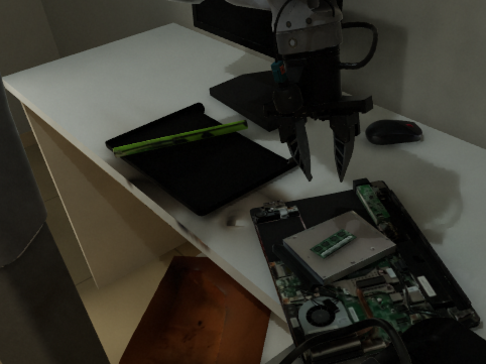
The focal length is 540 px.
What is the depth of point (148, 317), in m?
0.86
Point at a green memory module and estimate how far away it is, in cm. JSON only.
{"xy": [340, 235], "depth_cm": 78.2}
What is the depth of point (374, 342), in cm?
65.6
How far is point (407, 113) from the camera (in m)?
1.11
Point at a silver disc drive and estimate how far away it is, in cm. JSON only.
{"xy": [349, 259], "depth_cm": 74.9}
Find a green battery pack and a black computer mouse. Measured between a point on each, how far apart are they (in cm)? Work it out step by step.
Green battery pack: pixel (188, 135), depth ≈ 105.7 cm
Black computer mouse: pixel (380, 134), depth ≈ 102.3 cm
Gap across the image ≈ 37.0 cm
Depth gap = 105.7 - 102.3 = 3.4 cm
Total distance = √(gap across the image² + depth gap²) = √(37.0² + 3.4²) = 37.2 cm
